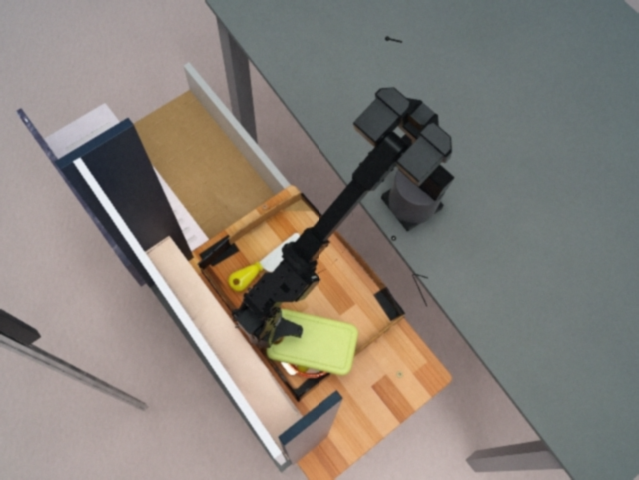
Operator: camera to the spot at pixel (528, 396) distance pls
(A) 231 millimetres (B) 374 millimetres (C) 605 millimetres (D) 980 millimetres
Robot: (D) 980 millimetres
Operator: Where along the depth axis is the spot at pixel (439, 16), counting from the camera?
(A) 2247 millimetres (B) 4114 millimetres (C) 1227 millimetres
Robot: (C) 1227 millimetres
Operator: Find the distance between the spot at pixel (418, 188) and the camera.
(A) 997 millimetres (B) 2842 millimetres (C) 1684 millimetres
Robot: (A) 997 millimetres
